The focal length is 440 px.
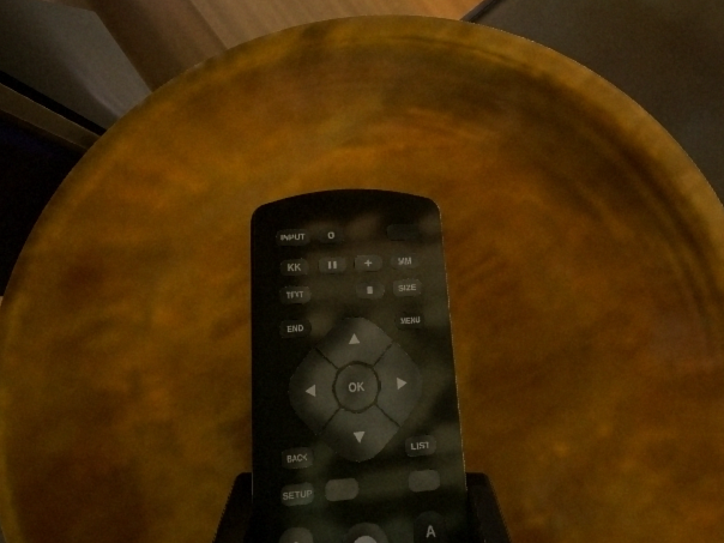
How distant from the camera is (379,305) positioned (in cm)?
11.7

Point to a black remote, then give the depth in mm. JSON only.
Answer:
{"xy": [381, 484], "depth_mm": 107}

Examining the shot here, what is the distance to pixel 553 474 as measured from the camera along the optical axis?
220 millimetres

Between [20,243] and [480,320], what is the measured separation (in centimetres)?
23.2

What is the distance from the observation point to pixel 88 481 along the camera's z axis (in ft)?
0.621

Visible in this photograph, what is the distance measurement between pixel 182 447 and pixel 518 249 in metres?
0.205

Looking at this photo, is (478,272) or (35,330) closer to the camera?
(35,330)

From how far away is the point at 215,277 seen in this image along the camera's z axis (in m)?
0.239

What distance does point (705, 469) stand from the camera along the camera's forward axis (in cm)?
16.1

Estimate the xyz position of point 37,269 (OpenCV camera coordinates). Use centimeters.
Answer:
(-11.9, -0.1, 16.1)

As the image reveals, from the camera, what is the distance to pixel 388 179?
0.229 meters

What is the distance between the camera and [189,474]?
0.747ft

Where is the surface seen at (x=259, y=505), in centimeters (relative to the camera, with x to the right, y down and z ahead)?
(-2.5, 5.6, 10.4)

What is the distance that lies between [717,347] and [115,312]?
249 mm

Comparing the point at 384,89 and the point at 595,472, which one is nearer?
the point at 384,89

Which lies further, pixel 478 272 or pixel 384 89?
pixel 478 272

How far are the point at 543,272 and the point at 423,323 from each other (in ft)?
0.432

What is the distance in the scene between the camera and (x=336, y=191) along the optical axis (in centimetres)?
12.3
